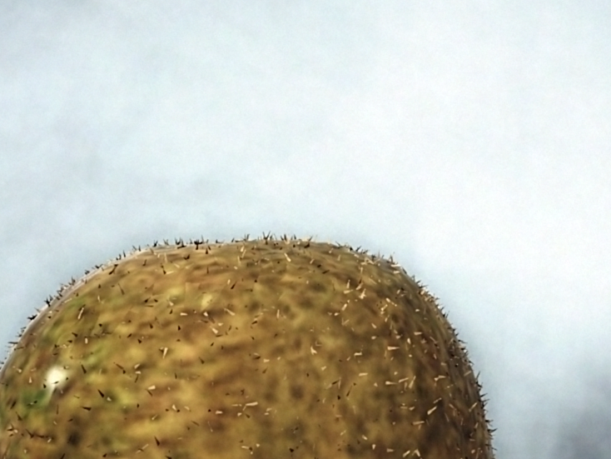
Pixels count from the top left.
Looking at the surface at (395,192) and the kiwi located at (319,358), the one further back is the surface at (395,192).
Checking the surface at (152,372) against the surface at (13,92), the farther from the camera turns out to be the surface at (13,92).
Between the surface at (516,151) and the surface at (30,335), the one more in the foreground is the surface at (30,335).
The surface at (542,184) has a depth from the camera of 12.3 centimetres.
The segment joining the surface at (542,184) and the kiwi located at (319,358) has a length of 6.5 centimetres.
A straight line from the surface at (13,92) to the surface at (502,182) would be 7.5 centimetres long.
